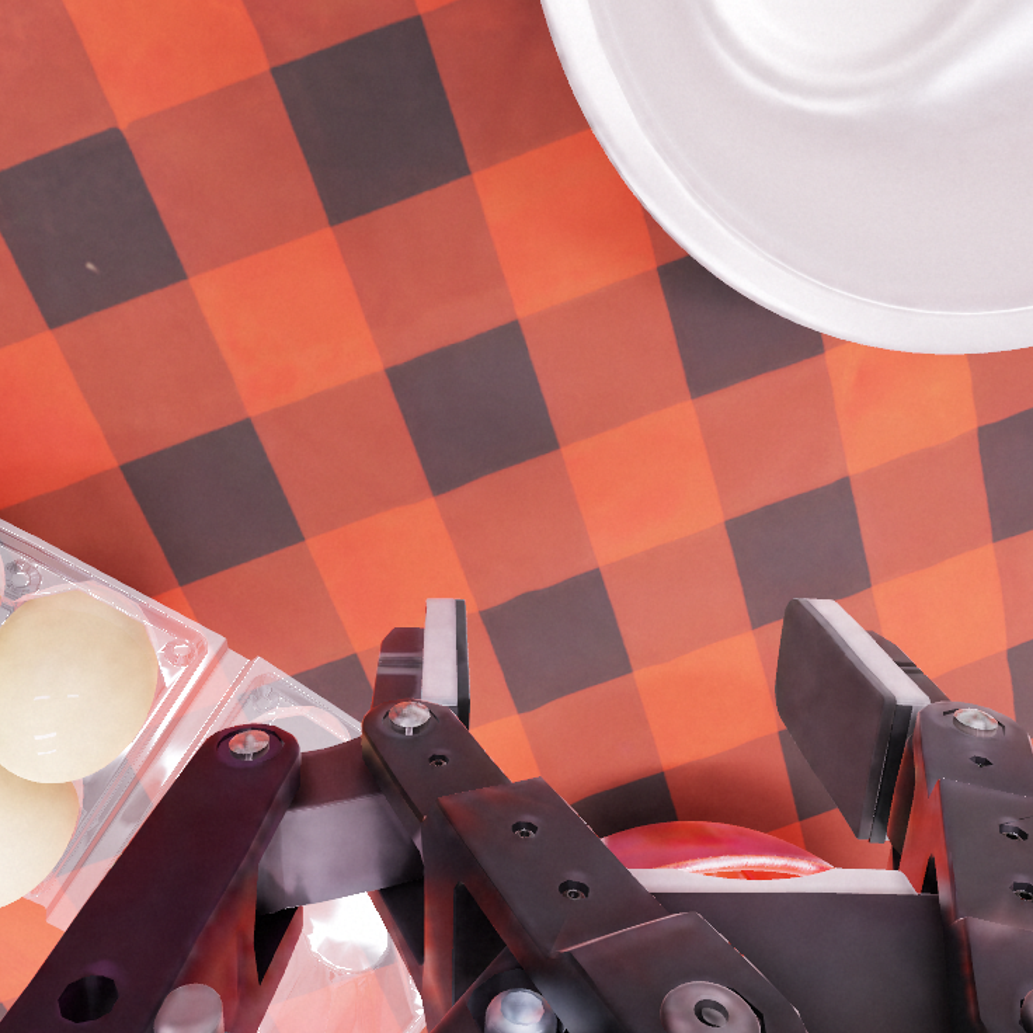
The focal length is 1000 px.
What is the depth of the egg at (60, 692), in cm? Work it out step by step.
Physical size ≈ 4.7 cm
Edges: (18, 775), (106, 605)
Size in pixels = √((106 - 18)² + (775 - 605)²) = 191 px
Depth = focal length · physical size / size in pixels = 1000 · 4.7 / 191 = 24.6 cm
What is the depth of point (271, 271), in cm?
26.8
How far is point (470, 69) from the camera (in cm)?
25.5
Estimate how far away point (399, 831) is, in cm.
12.0
